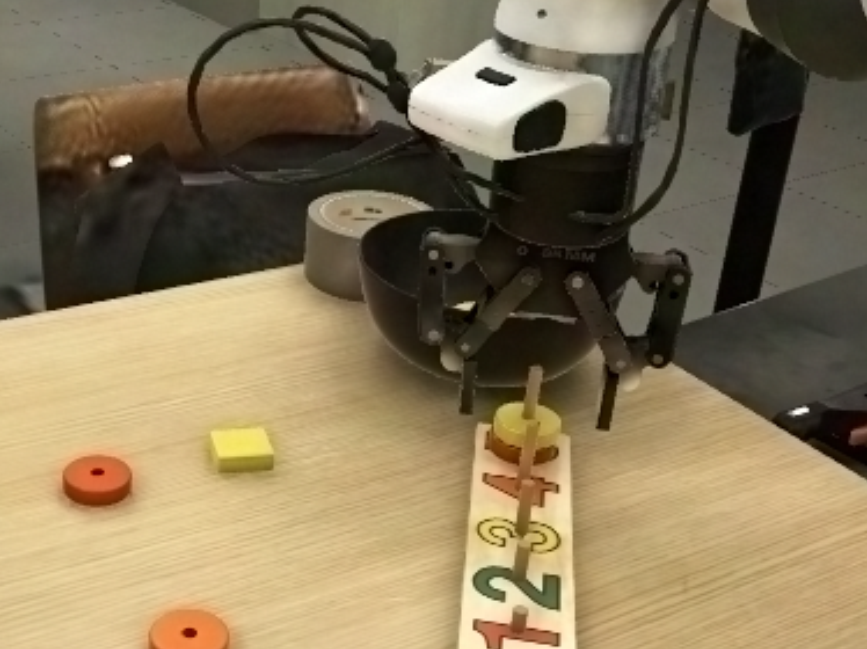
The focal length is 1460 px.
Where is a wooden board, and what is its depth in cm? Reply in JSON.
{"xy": [536, 559], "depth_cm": 72.8}
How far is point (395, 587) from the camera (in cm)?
72.2
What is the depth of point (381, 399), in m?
0.893
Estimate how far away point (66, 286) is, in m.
1.434
